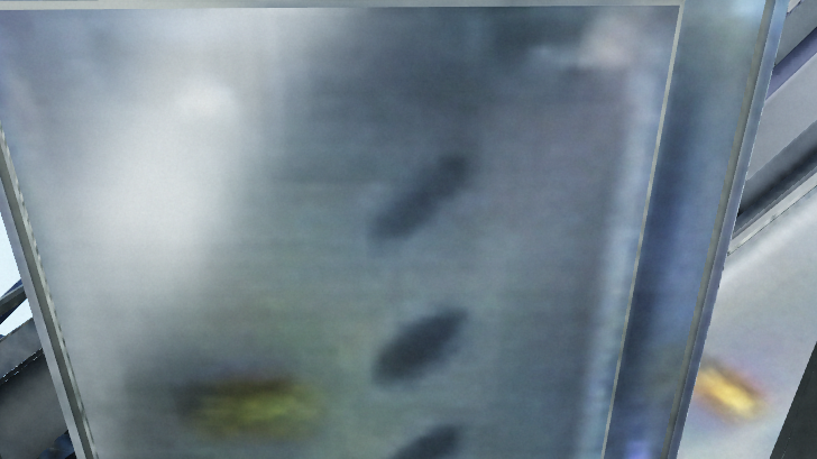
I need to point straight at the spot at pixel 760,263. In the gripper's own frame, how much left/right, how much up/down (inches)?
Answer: 2.6 inches right, 0.5 inches down.
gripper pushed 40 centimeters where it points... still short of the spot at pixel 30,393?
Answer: No.
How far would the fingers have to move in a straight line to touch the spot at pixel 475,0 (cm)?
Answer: 4.6 centimeters.
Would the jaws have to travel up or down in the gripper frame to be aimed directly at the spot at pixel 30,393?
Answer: Down.
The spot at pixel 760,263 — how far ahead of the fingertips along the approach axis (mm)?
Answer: 50 millimeters.
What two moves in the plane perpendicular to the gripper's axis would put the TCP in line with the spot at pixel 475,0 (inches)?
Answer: 0.3 inches right, 1.8 inches up.
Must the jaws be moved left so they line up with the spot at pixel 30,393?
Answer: Yes.
